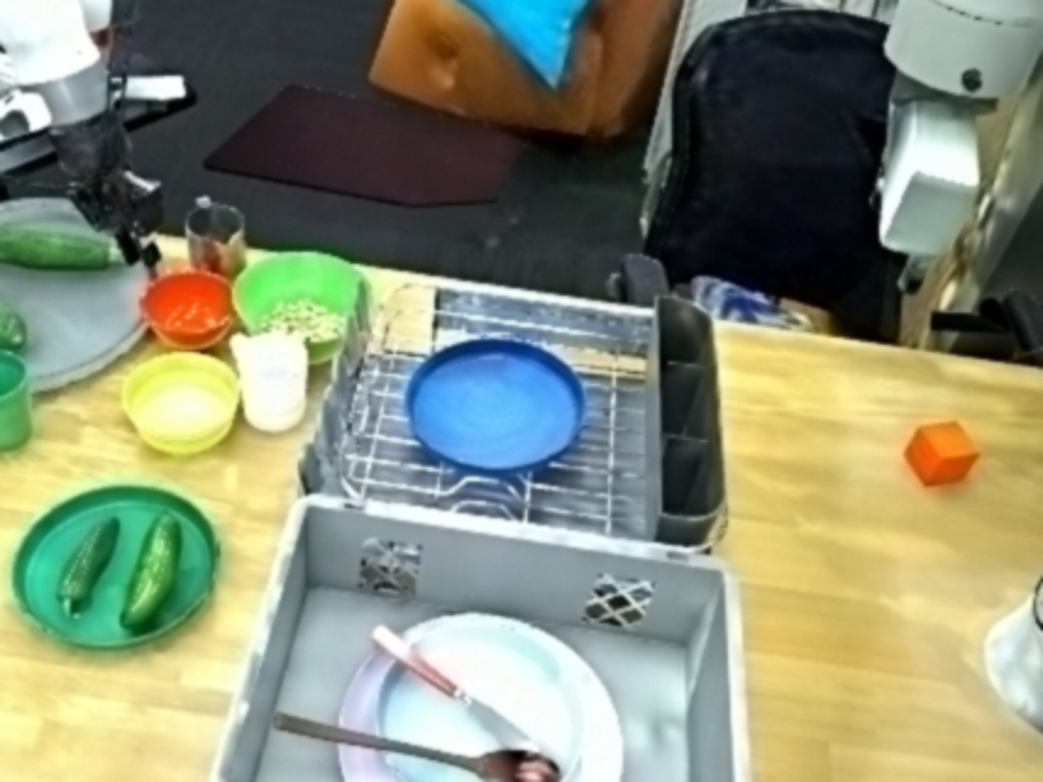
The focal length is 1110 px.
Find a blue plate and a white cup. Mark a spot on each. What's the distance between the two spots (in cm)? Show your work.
Blue plate: at (462, 419), depth ≈ 113.2 cm
White cup: at (274, 370), depth ≈ 122.5 cm
Offset across the image ≈ 21.5 cm
Depth offset = 122.5 − 113.2 = 9.3 cm
Total distance = √(offset across the image² + depth offset²) = √(21.5² + 9.3²) = 23.4 cm
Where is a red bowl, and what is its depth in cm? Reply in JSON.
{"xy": [208, 314], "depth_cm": 131.3}
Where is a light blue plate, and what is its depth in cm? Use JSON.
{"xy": [541, 678], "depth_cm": 101.3}
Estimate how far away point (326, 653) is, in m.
1.02
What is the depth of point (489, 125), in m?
3.08
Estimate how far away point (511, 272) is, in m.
2.66
